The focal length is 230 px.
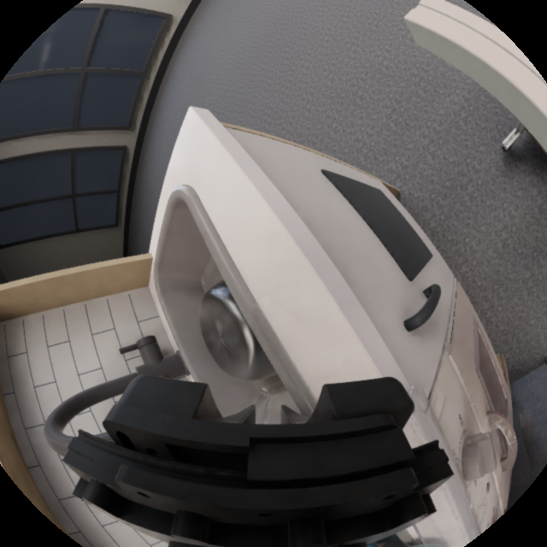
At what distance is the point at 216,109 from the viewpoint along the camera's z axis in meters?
1.149

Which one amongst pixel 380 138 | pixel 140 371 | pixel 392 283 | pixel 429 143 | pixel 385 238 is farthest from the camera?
pixel 380 138

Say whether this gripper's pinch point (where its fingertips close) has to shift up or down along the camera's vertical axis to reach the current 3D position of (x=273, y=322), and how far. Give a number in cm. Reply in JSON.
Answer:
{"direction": "up", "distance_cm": 6.6}

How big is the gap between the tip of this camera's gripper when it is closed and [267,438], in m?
0.125

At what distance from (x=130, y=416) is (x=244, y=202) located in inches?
4.58

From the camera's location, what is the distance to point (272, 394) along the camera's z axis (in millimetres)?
250

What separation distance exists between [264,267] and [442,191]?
25.72 inches

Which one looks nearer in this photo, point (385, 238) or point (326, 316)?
point (326, 316)

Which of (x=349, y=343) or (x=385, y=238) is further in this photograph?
(x=385, y=238)

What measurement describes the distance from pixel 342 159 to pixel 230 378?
0.746m

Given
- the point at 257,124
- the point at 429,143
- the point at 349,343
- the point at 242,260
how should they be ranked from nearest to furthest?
the point at 349,343 < the point at 242,260 < the point at 429,143 < the point at 257,124

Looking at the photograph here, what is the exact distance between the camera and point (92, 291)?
0.255 metres

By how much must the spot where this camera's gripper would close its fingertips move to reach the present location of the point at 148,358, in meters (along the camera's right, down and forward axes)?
(-0.151, 0.011, 0.102)

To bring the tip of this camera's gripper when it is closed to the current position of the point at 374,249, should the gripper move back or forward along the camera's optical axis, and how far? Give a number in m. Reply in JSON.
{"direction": "forward", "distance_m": 0.038}

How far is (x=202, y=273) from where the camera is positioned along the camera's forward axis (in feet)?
1.014

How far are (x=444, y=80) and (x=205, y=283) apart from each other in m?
0.849

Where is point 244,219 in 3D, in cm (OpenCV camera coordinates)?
(-1.7, -3.1, 12.9)

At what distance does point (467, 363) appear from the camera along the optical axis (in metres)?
0.166

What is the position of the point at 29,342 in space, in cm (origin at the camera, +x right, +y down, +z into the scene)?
(-33.4, 9.4, 17.5)

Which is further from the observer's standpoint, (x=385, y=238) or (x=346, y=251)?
(x=385, y=238)

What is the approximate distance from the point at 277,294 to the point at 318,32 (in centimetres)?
115.3

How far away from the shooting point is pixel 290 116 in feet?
2.648

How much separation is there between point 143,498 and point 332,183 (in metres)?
0.255

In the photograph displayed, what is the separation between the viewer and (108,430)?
3.1 cm

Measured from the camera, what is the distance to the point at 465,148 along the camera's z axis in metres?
0.411

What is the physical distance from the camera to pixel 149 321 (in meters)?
0.305

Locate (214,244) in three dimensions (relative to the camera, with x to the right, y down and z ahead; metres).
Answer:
(-0.038, -0.019, 0.147)
